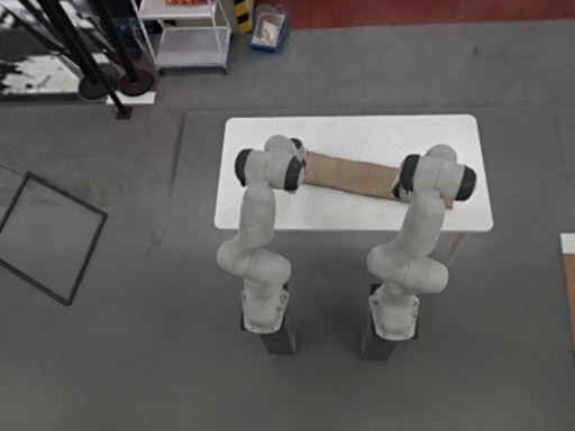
Work out how far the rack at x=198, y=47 is from the camera's viewpoint. [m] Number only.
Answer:
3.43
please estimate depth for the white rectangular strip at x=143, y=100
[m] Number only.
Answer:
3.39
What distance is there between the basket at x=266, y=49 and the post at x=143, y=79? [m] Number only.
Answer:
0.95
Tell me how far into the scene the basket at x=266, y=49 sits, measured from the camera. [m] Number only.
Answer:
3.46
Compute the norm of the vector from the rack at x=198, y=47 to the white rectangular strip at x=143, y=100. [m] Number only.
Answer:
0.57
Between the spot at x=436, y=301 and the post at x=143, y=79, which is at greater depth?
Answer:
post at x=143, y=79
What's the distance from my viewpoint to the spot at x=106, y=412? [m] Number only.
Answer:
2.47
Say the depth of the spot at x=194, y=166. [m] Number only.
Answer:
3.11
